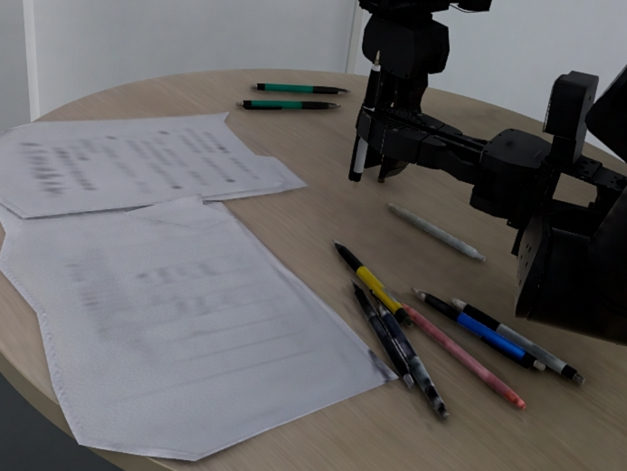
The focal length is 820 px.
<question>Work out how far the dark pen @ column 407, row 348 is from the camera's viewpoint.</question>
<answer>70.1 centimetres.</answer>
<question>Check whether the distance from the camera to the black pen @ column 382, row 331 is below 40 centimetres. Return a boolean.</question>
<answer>False</answer>
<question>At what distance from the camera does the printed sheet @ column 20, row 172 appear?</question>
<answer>88.3 centimetres.</answer>
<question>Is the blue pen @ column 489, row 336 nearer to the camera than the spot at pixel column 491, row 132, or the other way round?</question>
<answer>The blue pen @ column 489, row 336.</answer>
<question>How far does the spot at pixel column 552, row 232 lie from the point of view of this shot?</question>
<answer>62.7 centimetres.</answer>
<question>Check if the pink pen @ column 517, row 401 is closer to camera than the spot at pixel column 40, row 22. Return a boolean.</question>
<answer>True</answer>
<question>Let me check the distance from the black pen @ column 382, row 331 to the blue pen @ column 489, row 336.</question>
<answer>10.1 centimetres.</answer>
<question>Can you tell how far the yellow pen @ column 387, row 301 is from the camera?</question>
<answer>76.1 centimetres.</answer>
